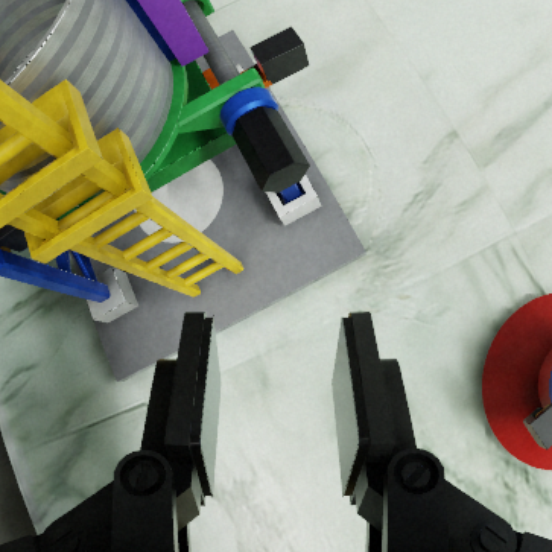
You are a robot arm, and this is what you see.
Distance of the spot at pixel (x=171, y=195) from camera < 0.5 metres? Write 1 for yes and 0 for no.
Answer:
1
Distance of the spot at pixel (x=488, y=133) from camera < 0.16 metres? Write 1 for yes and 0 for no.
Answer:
0
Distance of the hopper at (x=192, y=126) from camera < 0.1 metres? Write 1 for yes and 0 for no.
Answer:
0
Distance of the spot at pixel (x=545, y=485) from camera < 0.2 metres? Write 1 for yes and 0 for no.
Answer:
0
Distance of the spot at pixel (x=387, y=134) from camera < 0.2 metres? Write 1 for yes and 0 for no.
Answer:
0
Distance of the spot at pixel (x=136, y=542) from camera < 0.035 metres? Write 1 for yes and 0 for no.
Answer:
0
